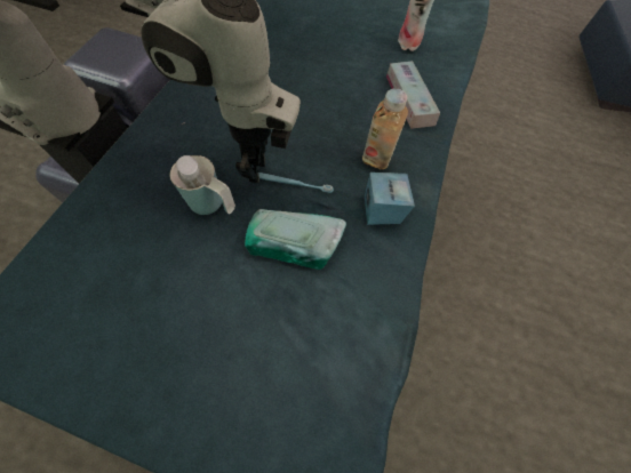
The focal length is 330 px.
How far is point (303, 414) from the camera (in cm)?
52.7
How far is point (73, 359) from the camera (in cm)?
54.6
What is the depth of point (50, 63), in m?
0.647
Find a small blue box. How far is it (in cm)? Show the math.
Position in the image: (383, 194)
Edges: (389, 172), (389, 223)
Size in the image = 223 − 172 = 51 px
True size ≈ 10.5 cm
Depth = focal length × true size ÷ size in the image = 330 × 10.5 ÷ 51 = 67.9 cm
